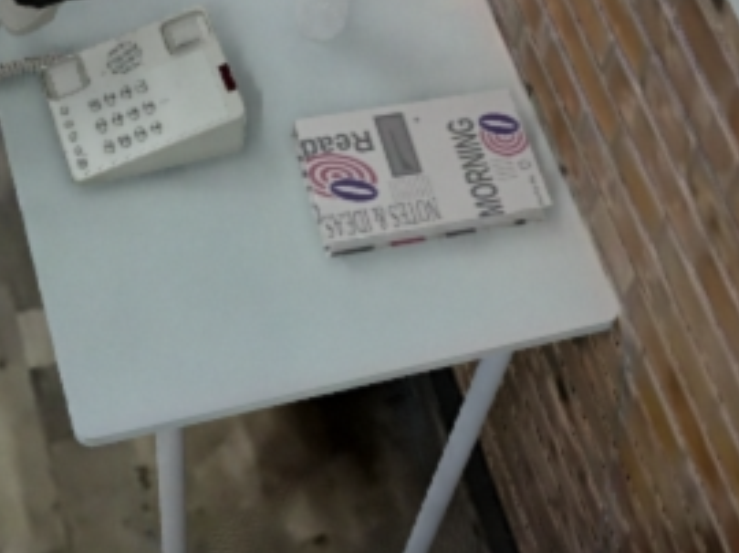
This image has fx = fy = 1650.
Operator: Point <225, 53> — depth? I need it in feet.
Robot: 6.4 ft
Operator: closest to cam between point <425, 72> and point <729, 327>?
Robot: Point <729, 327>
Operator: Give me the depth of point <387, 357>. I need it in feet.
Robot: 5.8 ft
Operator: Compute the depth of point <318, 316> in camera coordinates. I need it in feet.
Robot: 5.9 ft
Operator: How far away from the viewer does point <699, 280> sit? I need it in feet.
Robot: 5.4 ft
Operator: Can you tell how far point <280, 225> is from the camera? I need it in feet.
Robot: 6.0 ft
